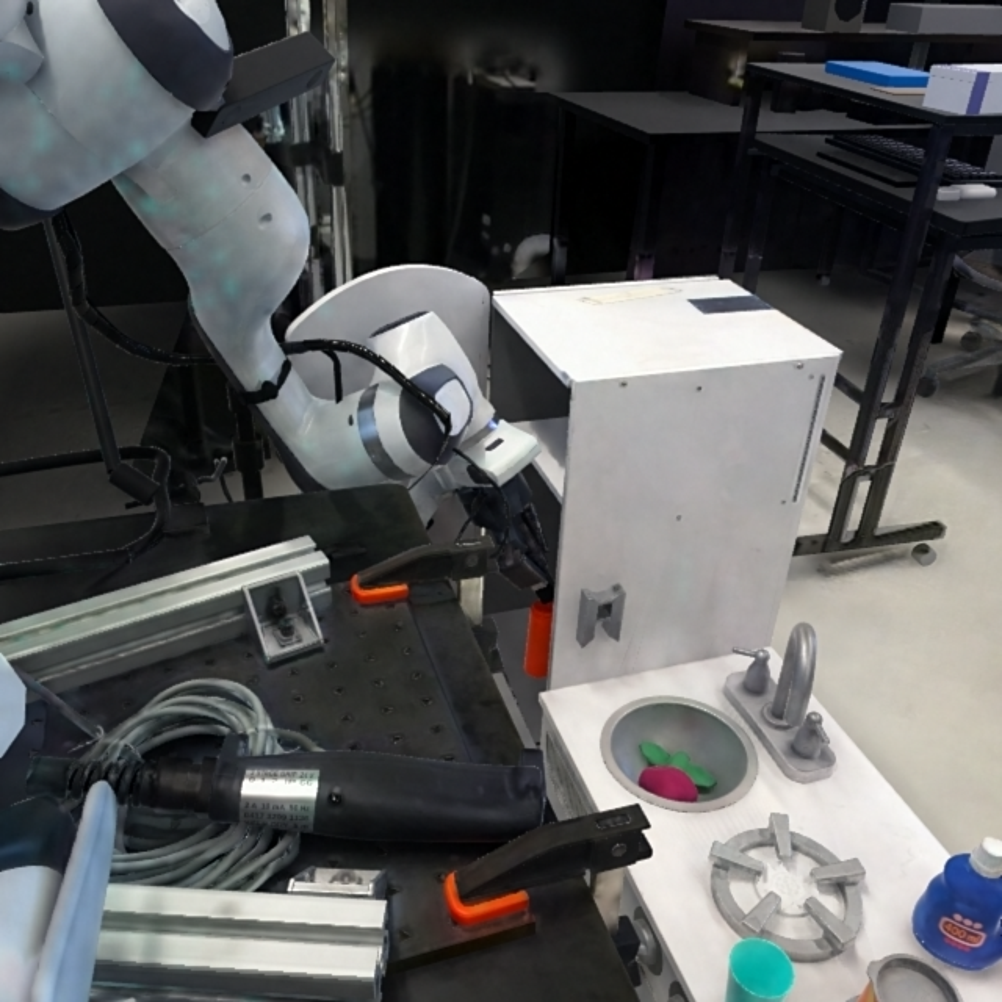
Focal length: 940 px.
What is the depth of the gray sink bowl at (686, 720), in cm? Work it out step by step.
Real span ≈ 16.4 cm
Edges: (602, 728), (755, 779)
Span in pixels = √((755 - 602)² + (779 - 728)²) = 161 px
Depth = focal length × real span / span in pixels = 940 × 16.4 / 161 = 95.8 cm
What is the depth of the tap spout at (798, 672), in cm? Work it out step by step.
Real span ≈ 9.6 cm
Edges: (786, 721), (810, 625)
Span in pixels = √((810 - 786)² + (721 - 625)²) = 99 px
Depth = focal length × real span / span in pixels = 940 × 9.6 / 99 = 91.2 cm
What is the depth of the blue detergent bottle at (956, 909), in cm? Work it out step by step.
Real span ≈ 9.9 cm
Edges: (956, 854), (956, 967)
Span in pixels = 967 - 854 = 113 px
Depth = focal length × real span / span in pixels = 940 × 9.9 / 113 = 82.4 cm
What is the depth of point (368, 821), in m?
0.47
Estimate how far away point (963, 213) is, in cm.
167.2
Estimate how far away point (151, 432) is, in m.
2.29
